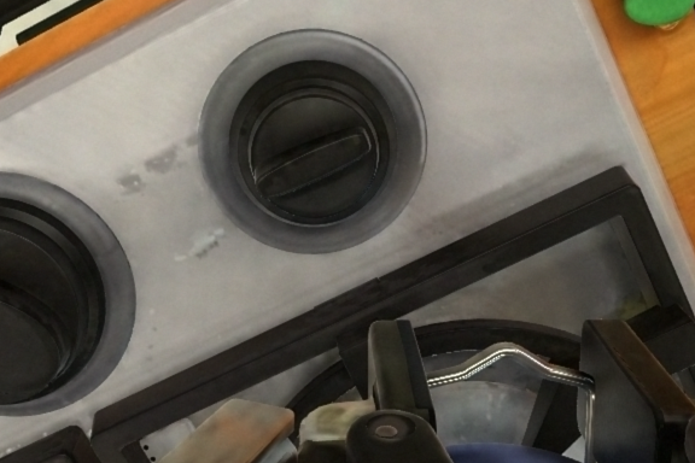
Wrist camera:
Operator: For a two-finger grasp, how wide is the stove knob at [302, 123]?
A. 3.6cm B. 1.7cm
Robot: A
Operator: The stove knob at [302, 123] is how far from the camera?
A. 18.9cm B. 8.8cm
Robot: A
